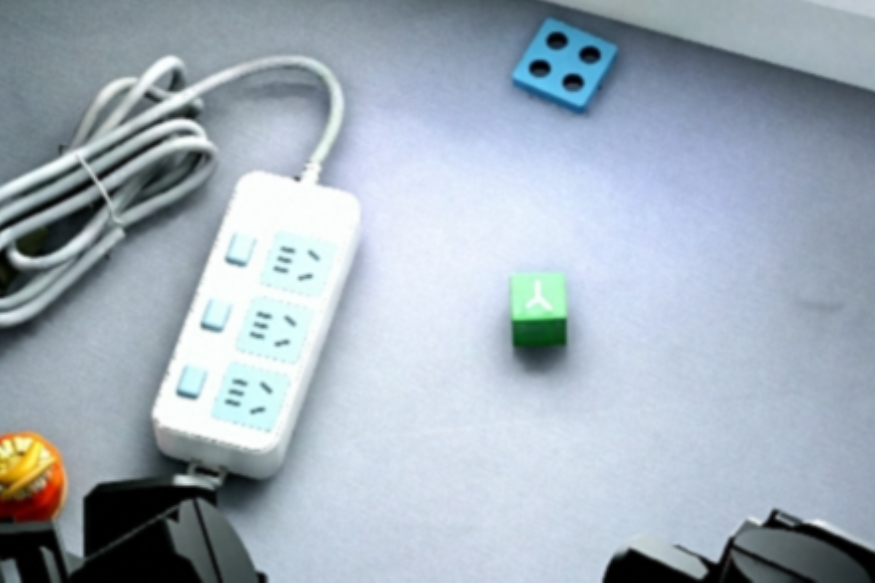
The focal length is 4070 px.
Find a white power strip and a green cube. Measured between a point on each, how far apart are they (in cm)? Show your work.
White power strip: pixel (291, 295), depth ≈ 217.2 cm
Green cube: pixel (545, 305), depth ≈ 216.2 cm
Difference across the image ≈ 13.5 cm
Depth difference = 217.2 - 216.2 = 1.0 cm
Total distance = √(difference across the image² + depth difference²) = √(13.5² + 1.0²) = 13.5 cm
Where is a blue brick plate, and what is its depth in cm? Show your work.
Location: (567, 64)
Edge pixels: (527, 49), (602, 82)
Apparent span = √((602 - 527)² + (82 - 49)²) = 82 px
True span ≈ 4.6 cm
Depth = focal length × true span / apparent span = 4070 × 4.6 / 82 = 228.3 cm
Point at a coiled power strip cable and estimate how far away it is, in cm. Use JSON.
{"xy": [4, 243], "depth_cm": 218.9}
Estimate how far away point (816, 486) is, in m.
2.13
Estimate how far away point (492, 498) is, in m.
2.14
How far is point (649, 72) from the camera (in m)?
2.27
